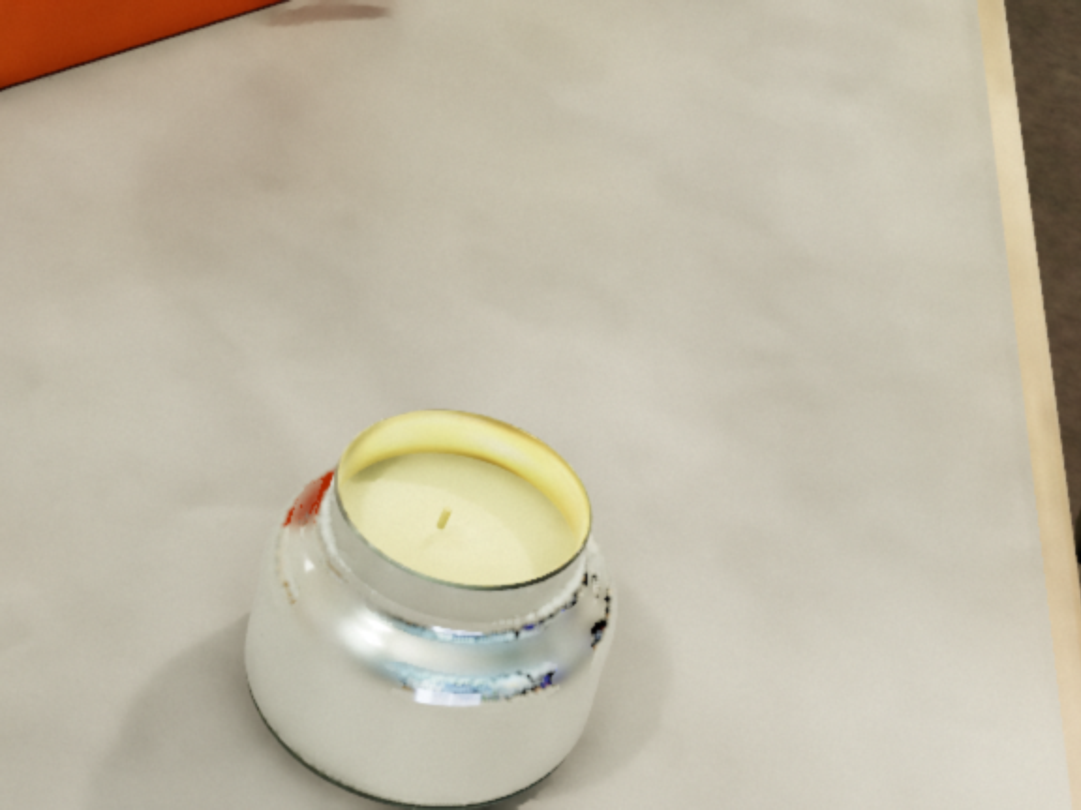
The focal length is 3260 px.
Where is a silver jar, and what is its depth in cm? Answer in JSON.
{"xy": [408, 572], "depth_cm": 70.1}
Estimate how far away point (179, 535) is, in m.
0.780
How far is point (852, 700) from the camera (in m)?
0.793
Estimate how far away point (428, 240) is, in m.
0.890
